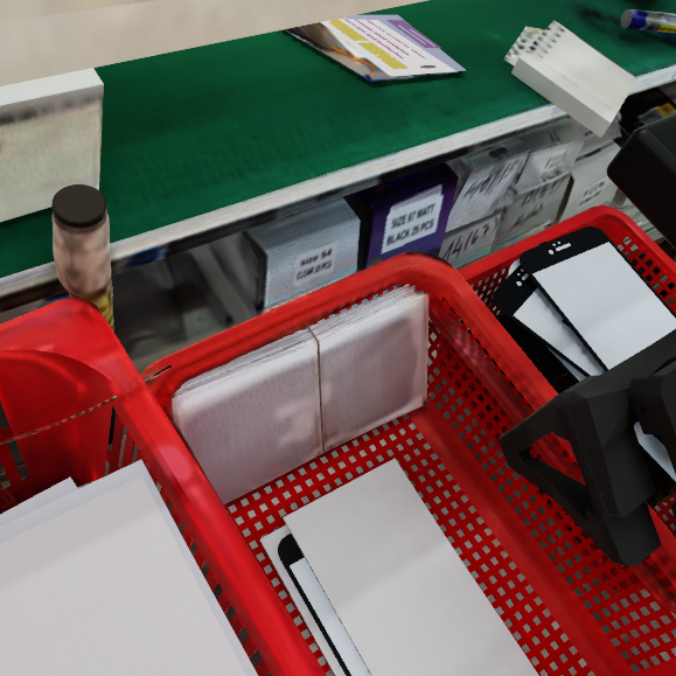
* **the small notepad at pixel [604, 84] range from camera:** 0.491 metres
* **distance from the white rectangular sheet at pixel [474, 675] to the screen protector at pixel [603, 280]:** 0.238 metres
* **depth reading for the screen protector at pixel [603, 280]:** 0.452 metres
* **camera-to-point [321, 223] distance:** 0.478 metres
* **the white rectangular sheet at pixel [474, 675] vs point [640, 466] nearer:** point [640, 466]
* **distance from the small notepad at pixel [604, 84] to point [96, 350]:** 0.366 metres
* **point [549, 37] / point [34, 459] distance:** 0.419 metres
